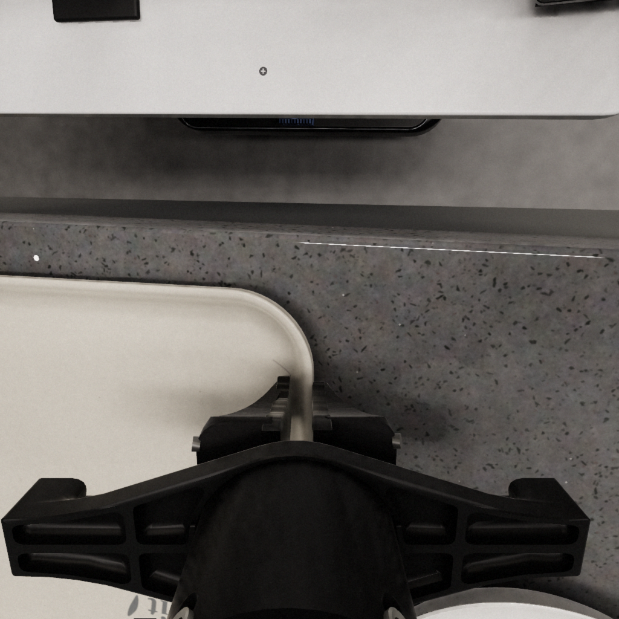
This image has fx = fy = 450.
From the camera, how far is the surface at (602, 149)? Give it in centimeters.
The image puts the surface at (602, 149) at a depth of 91.8 cm.
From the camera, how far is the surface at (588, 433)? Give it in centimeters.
The image puts the surface at (588, 433) at a depth of 20.6 cm.
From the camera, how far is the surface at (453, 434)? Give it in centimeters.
The image puts the surface at (453, 434) at a depth of 21.9 cm.
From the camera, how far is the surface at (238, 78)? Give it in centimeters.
The image puts the surface at (238, 78) at a depth of 28.6 cm.
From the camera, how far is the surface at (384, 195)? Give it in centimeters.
The image puts the surface at (384, 195) at a depth of 102.9 cm.
